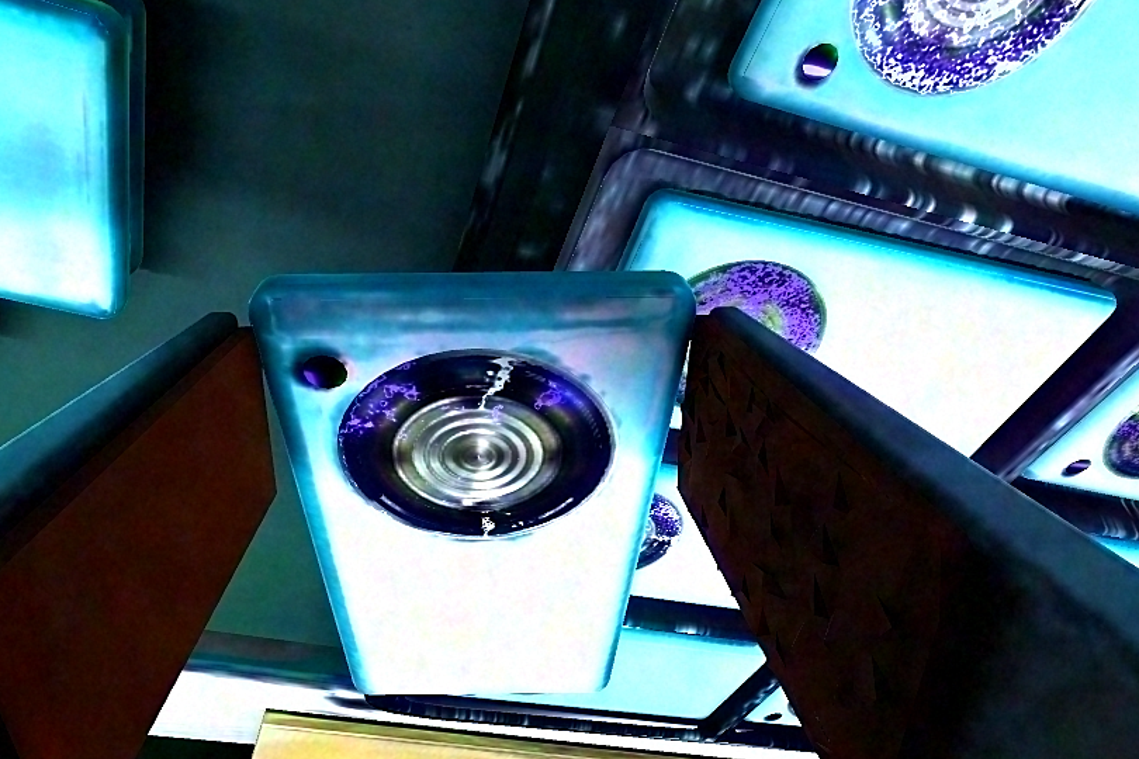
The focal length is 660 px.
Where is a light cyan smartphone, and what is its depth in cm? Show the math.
Pixel: (537, 467)
Edges: (297, 484), (656, 481)
Apparent size = √((656 - 297)² + (484 - 481)²) = 359 px
Physical size ≈ 5.3 cm
Depth = focal length · physical size / apparent size = 660 · 5.3 / 359 = 9.7 cm
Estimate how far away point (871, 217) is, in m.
0.13
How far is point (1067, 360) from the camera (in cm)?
15.1
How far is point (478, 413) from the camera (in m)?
0.09
